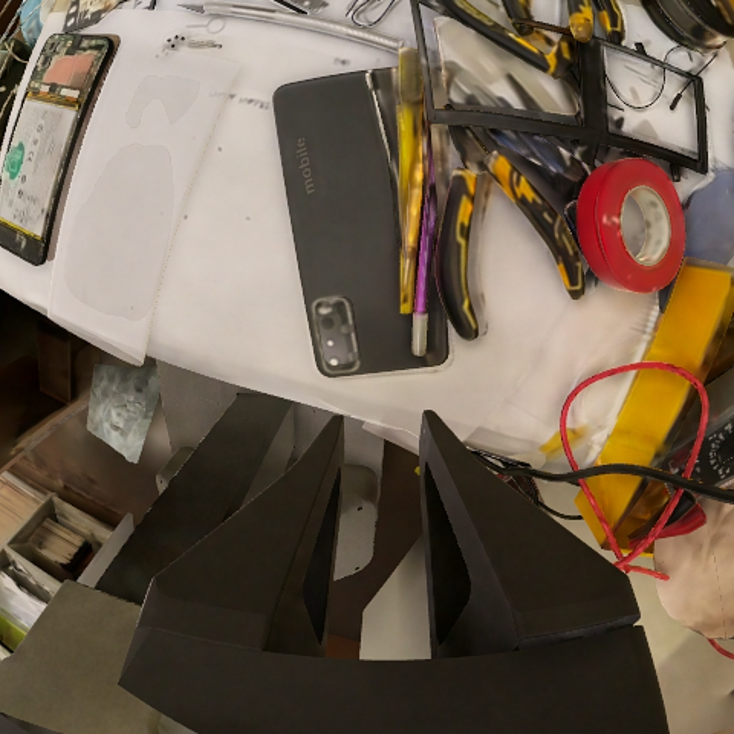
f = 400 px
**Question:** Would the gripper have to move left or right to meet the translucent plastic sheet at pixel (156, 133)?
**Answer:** left

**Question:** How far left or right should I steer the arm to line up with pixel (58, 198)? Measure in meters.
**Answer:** 0.212 meters left

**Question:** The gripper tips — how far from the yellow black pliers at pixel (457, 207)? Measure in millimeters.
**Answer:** 121 millimeters

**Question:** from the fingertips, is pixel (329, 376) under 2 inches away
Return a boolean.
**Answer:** false

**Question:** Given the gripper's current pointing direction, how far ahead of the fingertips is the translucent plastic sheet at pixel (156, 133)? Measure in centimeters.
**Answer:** 12.5 centimeters

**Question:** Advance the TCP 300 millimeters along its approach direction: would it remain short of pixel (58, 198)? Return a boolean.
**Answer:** false

